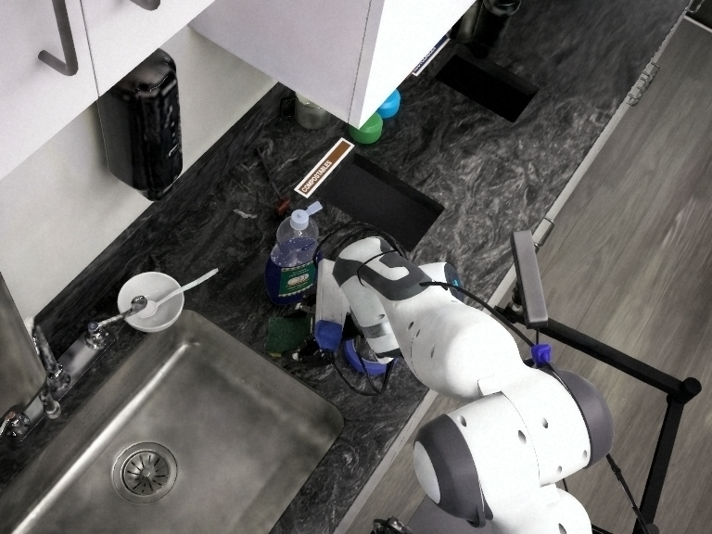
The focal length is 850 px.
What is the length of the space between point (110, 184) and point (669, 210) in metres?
2.204

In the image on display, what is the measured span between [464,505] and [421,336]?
20.7 centimetres

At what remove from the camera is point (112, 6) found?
23.43 inches

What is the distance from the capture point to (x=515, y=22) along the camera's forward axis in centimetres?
213.0

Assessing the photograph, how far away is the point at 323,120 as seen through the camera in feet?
6.075

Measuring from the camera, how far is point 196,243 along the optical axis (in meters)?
1.685

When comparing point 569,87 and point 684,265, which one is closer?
point 569,87

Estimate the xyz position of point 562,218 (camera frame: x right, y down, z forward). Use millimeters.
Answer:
(713, -168, 2934)

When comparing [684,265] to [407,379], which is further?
[684,265]

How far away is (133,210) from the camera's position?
1548 millimetres

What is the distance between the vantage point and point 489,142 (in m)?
1.918

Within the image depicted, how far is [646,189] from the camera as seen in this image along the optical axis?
3049 millimetres

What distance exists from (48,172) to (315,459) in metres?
0.744

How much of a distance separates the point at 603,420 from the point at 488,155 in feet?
3.581

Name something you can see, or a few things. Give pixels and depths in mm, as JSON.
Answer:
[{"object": "wall cupboard door", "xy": [413, 23], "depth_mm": 1232}, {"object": "dark glossy cylinder", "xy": [499, 10], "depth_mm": 1900}, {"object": "faucet handle", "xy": [137, 300], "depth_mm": 1486}]

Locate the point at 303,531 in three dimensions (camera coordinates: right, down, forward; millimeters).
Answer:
(-88, 445, 1428)

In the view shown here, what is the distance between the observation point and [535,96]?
6.589 feet

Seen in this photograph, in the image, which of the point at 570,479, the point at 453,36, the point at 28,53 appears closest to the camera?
the point at 28,53
